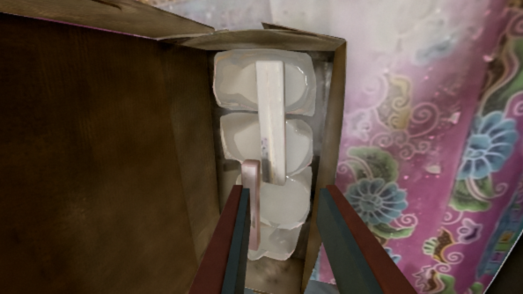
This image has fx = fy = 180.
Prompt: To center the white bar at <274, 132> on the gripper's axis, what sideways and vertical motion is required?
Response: left 0.1 in, up 0.6 in

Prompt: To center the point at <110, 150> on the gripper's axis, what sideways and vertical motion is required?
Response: left 3.5 in, up 0.7 in

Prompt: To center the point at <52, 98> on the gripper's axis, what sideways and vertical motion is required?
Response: left 3.6 in, up 1.8 in

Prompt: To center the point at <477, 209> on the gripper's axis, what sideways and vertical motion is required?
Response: right 6.3 in, down 1.8 in

